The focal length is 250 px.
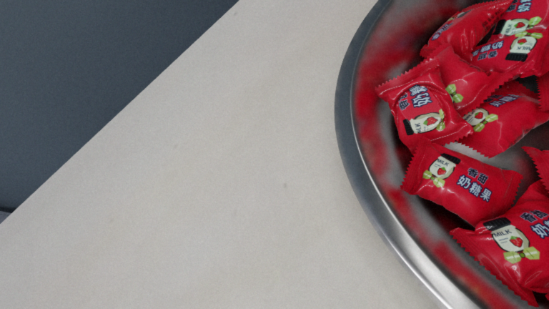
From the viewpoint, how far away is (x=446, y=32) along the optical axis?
13.6 cm

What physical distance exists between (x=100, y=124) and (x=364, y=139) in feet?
2.186

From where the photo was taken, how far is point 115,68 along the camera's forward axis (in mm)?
539

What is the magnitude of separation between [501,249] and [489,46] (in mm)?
97

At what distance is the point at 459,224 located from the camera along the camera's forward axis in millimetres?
107

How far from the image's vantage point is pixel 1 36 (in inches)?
16.76

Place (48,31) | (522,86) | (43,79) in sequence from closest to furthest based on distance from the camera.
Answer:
1. (522,86)
2. (48,31)
3. (43,79)

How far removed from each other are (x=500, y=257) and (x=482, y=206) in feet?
0.065

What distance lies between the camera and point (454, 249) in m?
0.095

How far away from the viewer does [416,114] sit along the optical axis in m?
0.122

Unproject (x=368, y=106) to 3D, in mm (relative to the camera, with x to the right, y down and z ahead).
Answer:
(48, -25, 128)

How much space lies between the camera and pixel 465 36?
5.07 inches

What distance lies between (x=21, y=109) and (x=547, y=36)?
2.434 feet

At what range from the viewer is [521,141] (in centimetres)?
11.1

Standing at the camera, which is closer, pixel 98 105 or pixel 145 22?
pixel 145 22

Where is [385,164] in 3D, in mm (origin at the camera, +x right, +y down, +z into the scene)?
(51, 5, 114)

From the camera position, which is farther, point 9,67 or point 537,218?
point 9,67
